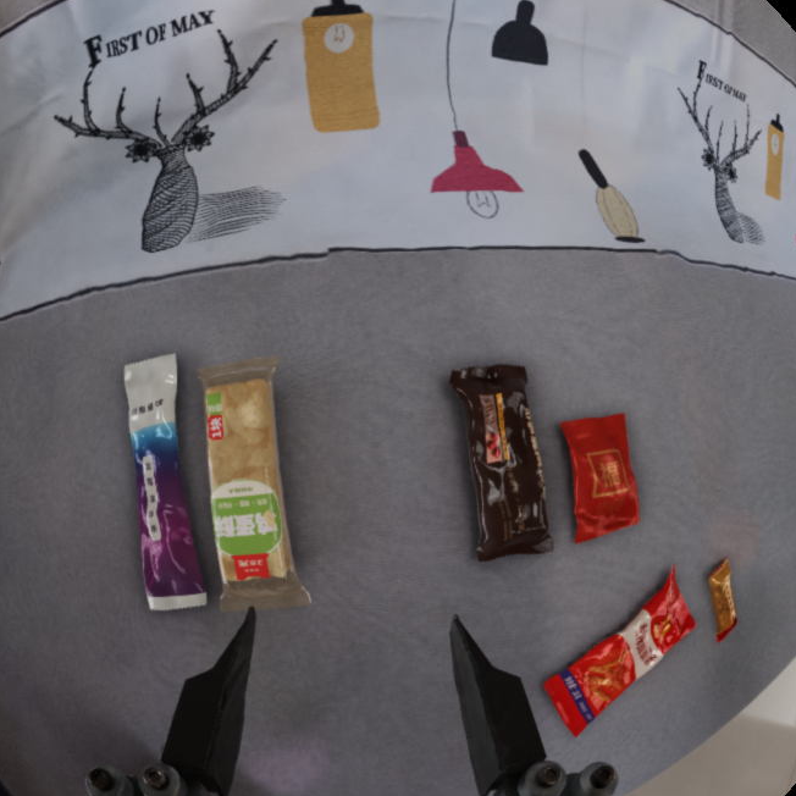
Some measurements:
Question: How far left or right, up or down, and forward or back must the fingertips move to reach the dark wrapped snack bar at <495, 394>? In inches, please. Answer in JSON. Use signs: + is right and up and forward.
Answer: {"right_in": 3.3, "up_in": 1.7, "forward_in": 4.8}

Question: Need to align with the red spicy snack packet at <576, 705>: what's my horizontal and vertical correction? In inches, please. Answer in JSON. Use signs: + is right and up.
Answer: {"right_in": 5.9, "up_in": -5.5}

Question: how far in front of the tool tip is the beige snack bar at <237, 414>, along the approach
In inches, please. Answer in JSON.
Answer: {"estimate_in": 4.3}

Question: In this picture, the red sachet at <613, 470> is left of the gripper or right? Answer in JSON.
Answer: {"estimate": "right"}

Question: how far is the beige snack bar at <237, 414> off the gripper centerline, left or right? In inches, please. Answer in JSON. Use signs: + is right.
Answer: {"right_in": -2.4}

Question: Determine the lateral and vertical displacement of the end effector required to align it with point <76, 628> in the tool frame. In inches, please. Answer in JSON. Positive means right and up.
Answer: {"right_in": -7.4, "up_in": -4.1}

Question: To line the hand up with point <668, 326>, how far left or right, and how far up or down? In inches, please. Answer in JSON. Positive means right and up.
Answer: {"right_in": 10.5, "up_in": 3.5}

